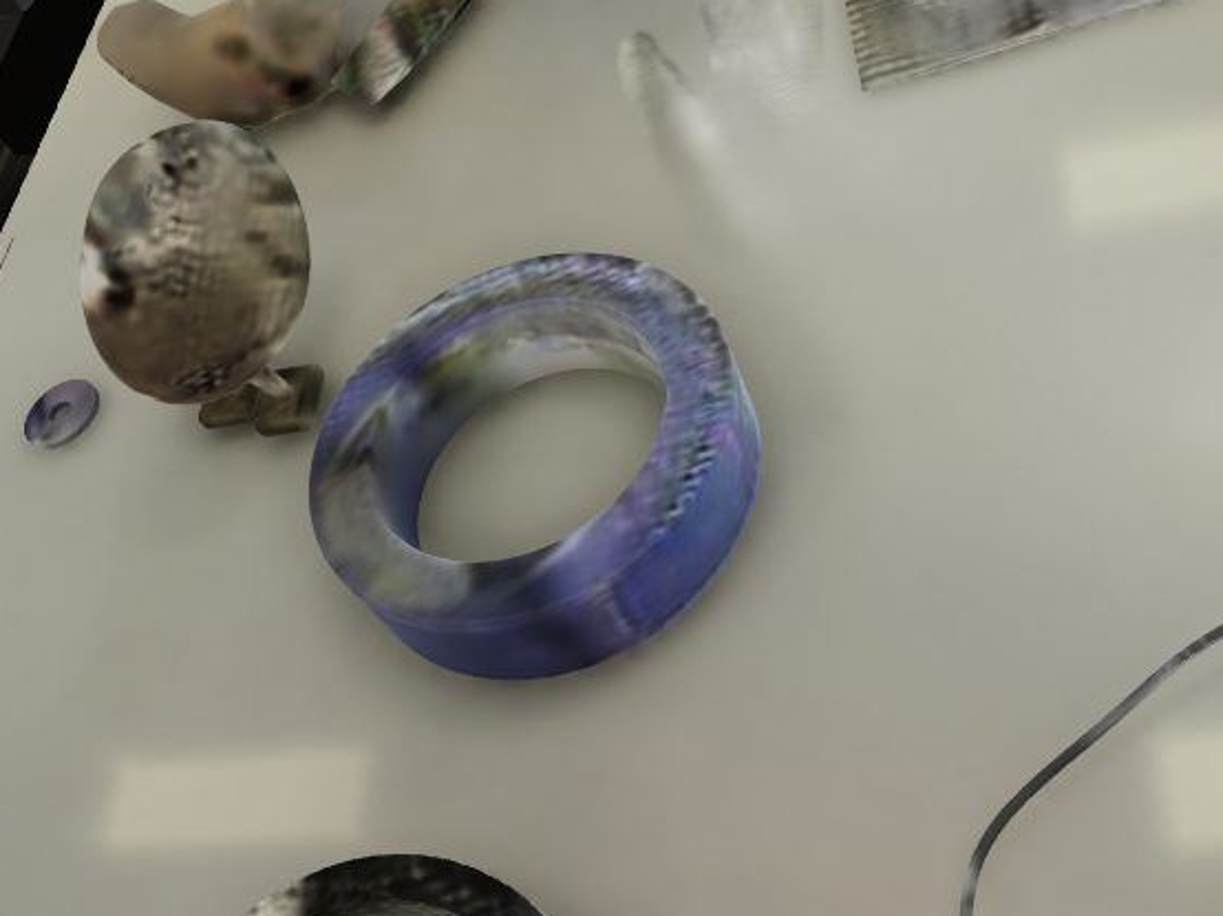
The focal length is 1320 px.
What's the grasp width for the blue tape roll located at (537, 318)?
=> Around 10.5 cm, I'd say.
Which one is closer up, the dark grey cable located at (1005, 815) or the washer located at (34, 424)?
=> I'd say the dark grey cable.
